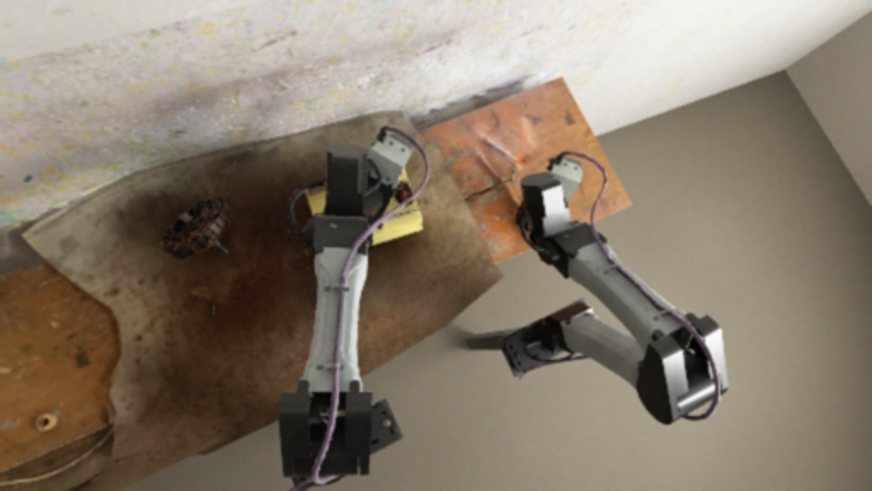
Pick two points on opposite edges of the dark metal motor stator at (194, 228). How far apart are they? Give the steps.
Physical span ≈ 11.4 cm
Edges: (167, 232), (227, 225)
Apparent span = √((227 - 167)² + (232 - 225)²) = 60 px
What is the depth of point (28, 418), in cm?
81.3
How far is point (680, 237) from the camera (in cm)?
190.8
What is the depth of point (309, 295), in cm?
92.1
